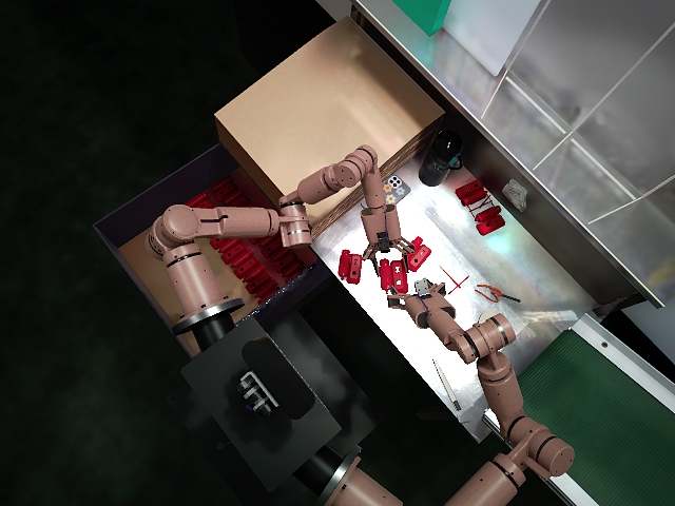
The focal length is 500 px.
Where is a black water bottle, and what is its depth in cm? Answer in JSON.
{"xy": [444, 142], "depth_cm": 140.0}
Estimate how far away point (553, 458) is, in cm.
91.1
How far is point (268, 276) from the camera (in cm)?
175.5
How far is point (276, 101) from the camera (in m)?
1.47
